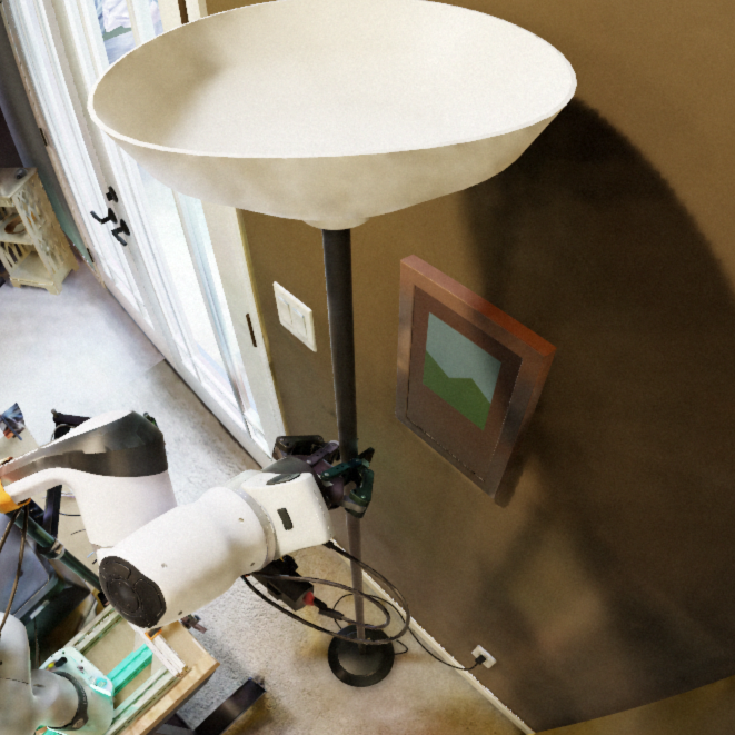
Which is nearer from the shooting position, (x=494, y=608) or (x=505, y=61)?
(x=505, y=61)

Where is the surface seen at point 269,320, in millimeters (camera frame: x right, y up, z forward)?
(-210, 101, 1183)

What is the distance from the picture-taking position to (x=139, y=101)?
313 millimetres

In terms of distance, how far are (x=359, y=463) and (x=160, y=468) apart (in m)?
0.235

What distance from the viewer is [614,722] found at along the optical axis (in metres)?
0.891

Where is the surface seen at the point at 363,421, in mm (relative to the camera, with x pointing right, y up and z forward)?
(-9, -107, 1095)

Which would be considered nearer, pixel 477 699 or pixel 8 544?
pixel 8 544

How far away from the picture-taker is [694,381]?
44.8 cm

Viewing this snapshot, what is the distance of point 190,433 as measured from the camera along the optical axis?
7.542 ft

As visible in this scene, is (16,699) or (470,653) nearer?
(16,699)

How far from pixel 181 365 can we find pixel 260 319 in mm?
1241

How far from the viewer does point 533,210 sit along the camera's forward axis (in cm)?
49.7

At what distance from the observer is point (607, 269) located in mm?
466

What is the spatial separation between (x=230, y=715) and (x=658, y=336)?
1648mm

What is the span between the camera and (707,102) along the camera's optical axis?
31.0 centimetres

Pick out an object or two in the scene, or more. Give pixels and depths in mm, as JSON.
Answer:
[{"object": "floor lamp", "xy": [326, 126], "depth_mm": 382}]

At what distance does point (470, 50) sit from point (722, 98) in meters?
0.183

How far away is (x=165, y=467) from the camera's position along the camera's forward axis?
19.18 inches
